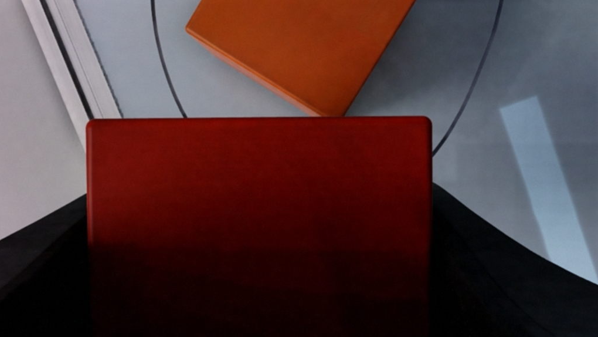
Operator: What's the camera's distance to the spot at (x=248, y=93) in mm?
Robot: 213 millimetres
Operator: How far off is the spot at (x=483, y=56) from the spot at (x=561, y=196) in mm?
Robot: 56 millimetres
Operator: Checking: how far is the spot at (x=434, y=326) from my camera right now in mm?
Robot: 94 millimetres
